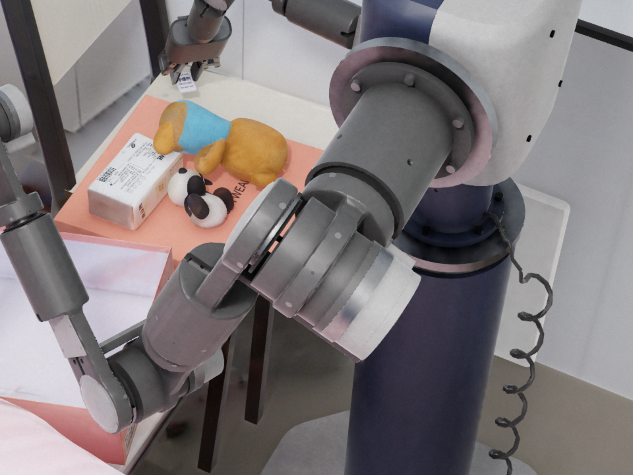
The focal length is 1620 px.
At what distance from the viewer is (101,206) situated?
237.0 cm

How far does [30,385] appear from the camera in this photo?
2.220m

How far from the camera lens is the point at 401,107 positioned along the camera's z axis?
1531 mm

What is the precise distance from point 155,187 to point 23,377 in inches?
13.63

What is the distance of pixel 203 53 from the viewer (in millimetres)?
2432

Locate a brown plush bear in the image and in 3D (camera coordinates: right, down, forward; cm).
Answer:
(241, 158), at (-11.0, -11.6, 238.7)

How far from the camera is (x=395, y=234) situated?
1.518m

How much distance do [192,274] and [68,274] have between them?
0.676 feet

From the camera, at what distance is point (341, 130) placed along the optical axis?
1532 mm

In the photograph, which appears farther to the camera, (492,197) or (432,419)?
(432,419)

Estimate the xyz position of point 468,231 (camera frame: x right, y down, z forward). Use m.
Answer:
(0.176, -0.006, 1.873)

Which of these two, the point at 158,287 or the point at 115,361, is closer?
the point at 115,361

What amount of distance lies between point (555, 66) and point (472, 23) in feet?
0.644

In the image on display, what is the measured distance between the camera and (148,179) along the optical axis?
93.35 inches

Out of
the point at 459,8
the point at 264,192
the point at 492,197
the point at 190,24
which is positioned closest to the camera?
the point at 264,192

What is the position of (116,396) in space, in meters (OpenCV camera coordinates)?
(-0.210, 0.166, 1.704)

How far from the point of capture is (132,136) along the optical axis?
2.439 metres

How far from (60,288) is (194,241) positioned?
681mm

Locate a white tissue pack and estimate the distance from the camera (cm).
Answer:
[138, 172], 237.8 cm
